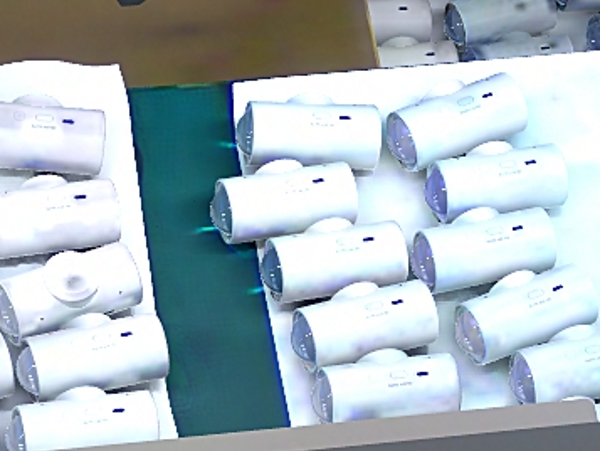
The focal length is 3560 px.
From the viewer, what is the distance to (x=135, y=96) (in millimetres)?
2648

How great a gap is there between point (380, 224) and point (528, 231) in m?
0.110

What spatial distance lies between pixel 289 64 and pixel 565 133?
0.418 metres

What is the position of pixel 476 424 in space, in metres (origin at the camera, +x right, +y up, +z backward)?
(0.068, -0.077, -1.365)

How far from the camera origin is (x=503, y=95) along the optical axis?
8.689ft

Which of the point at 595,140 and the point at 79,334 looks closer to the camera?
the point at 79,334

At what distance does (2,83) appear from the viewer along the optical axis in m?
2.632

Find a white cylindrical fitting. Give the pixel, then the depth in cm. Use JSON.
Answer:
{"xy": [310, 259], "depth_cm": 256.1}

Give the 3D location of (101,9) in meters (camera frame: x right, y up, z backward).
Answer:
(-0.170, 0.185, -3.049)

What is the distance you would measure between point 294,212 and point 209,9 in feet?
1.711

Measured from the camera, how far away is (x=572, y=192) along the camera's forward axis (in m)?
2.680

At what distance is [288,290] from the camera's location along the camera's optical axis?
8.400 ft

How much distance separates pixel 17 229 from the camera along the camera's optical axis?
2.533m

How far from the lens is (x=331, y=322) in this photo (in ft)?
8.338

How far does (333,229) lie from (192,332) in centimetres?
12.7

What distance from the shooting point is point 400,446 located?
1.334 meters
